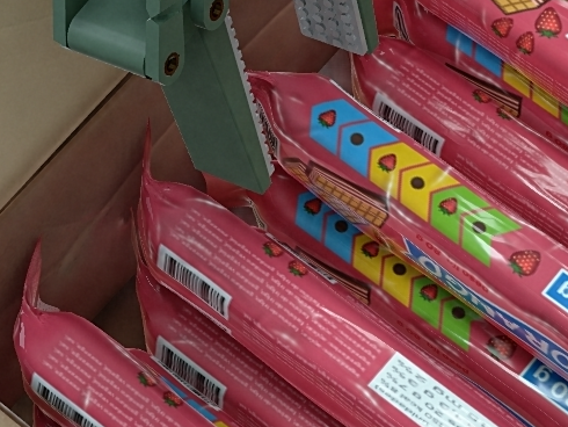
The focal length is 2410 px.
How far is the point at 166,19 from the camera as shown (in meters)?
0.58

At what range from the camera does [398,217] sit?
783 mm

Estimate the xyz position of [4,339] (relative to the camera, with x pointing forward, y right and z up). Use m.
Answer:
(0.803, -0.093, -0.042)

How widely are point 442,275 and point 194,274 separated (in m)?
0.08

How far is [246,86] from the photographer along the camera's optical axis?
2.084 feet

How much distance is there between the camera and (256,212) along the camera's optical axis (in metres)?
0.84

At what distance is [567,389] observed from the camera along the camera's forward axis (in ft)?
2.60

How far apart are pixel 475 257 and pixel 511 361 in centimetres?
4.7

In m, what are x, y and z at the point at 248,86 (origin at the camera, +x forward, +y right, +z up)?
(0.636, -0.009, 0.034)

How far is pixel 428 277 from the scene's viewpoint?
81.3 cm

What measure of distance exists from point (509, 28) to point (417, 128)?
0.05 metres

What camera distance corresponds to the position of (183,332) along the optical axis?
2.655 feet

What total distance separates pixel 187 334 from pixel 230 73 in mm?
201

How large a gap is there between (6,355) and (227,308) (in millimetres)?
87

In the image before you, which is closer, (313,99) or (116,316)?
(313,99)

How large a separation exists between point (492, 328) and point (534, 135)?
0.243 ft

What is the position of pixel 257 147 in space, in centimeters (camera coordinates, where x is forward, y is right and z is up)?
(64.9, -0.7, 1.8)

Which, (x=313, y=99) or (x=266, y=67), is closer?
(x=313, y=99)

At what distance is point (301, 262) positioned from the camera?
0.82 m

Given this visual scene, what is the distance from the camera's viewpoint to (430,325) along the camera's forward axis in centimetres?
80.6
